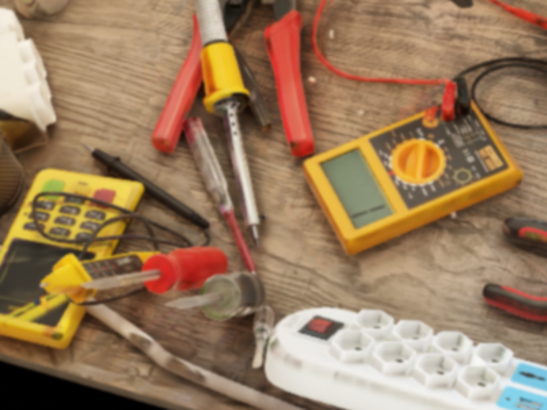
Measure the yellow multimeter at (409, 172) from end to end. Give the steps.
Actual size ≈ 12.7 cm
Edge pixels: (327, 218), (492, 128)
Size in the image = sqrt((492 - 327)^2 + (218 - 128)^2) = 188 px
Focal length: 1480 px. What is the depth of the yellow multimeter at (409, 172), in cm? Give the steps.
Distance = focal length * actual size / size in the image = 1480 * 12.7 / 188 = 100.0 cm
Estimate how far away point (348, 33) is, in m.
1.069
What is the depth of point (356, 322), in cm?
89.0
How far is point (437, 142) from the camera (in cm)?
98.8
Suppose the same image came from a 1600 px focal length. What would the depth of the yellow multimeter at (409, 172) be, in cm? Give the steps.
Distance = focal length * actual size / size in the image = 1600 * 12.7 / 188 = 108.1 cm
